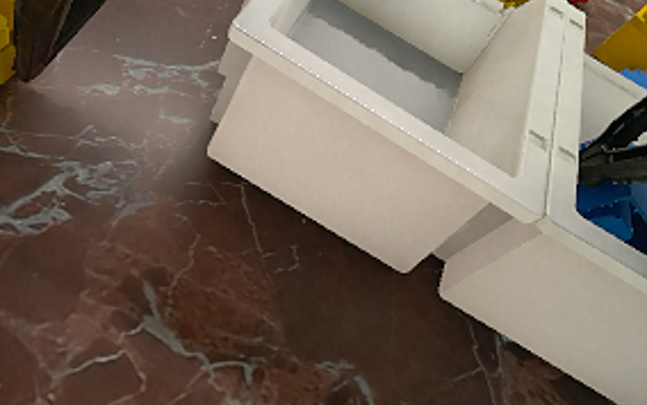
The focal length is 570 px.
In the comparison between the spot at pixel (x=486, y=58) and the spot at pixel (x=554, y=187), the closer to the camera is the spot at pixel (x=554, y=187).
With the spot at pixel (x=99, y=294) set to zero depth, the spot at pixel (x=623, y=35) sits at 213 mm.
Measured point to point, the spot at pixel (x=486, y=58) and the spot at pixel (x=488, y=269) are 137 mm apart.
The direct distance between the spot at pixel (x=99, y=294) and the spot at pixel (x=623, y=35) works out to 386 mm.
Measured point to point, the spot at pixel (x=254, y=356) and the spot at pixel (x=94, y=119) are 117 mm apart.
Along the camera's viewing axis, the spot at pixel (x=94, y=119) is 233 mm out.
The camera sees the spot at pixel (x=488, y=269) at a depth of 240 mm.
Relative to the camera, the spot at pixel (x=254, y=356) sits at a depth of 217 mm.
